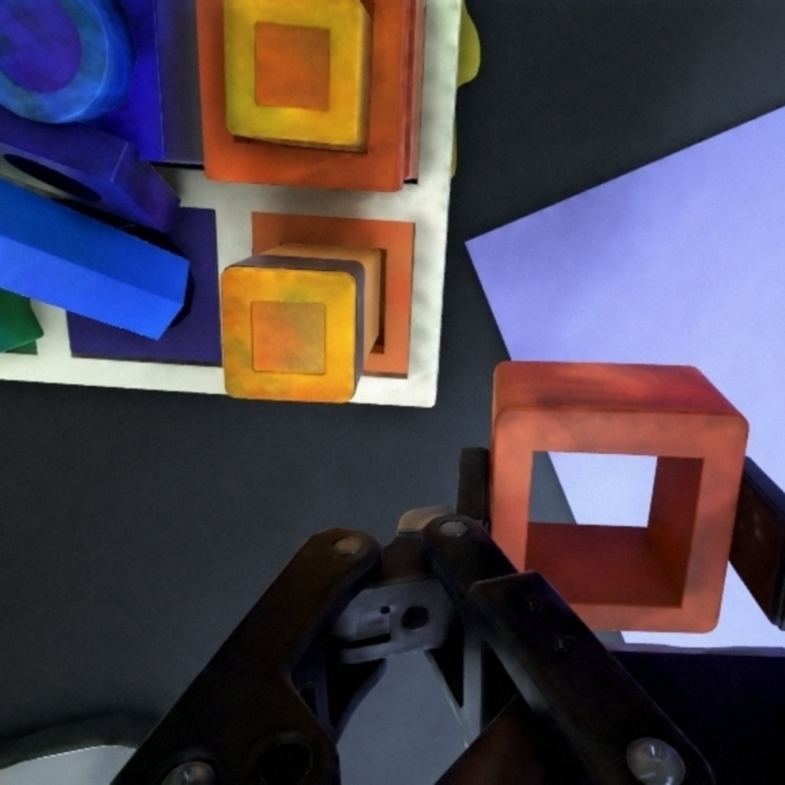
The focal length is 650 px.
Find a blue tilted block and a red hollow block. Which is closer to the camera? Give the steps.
Blue tilted block: pixel (83, 252), depth ≈ 19.5 cm
Red hollow block: pixel (679, 560), depth ≈ 15.5 cm
Depths: 15.5 < 19.5
Closer to the camera: red hollow block
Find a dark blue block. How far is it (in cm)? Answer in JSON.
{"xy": [55, 165], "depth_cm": 17.7}
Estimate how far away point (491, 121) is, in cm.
22.6
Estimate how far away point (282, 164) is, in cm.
18.2
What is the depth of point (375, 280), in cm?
22.4
